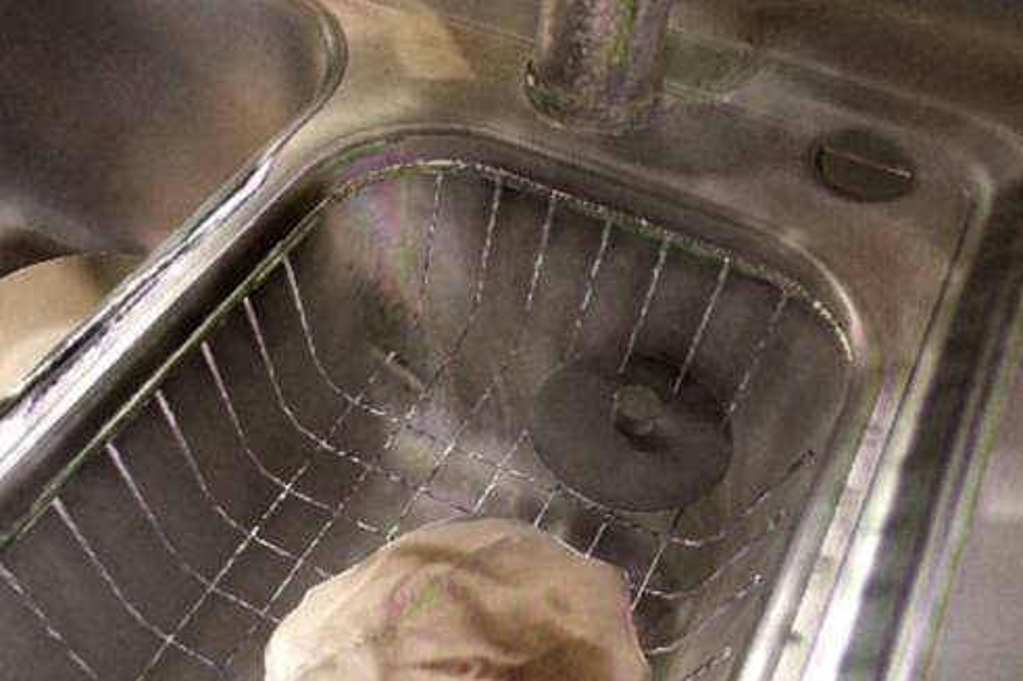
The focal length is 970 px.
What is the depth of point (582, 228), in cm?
36.5
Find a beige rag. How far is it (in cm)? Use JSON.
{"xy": [398, 659], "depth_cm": 29.5}
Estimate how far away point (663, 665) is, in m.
0.393
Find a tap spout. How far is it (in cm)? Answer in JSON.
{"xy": [584, 84], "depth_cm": 34.9}
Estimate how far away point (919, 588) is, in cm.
24.2
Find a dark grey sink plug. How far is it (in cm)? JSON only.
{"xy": [615, 452], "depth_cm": 35.7}
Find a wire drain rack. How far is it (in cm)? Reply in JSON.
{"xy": [96, 442], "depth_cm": 28.4}
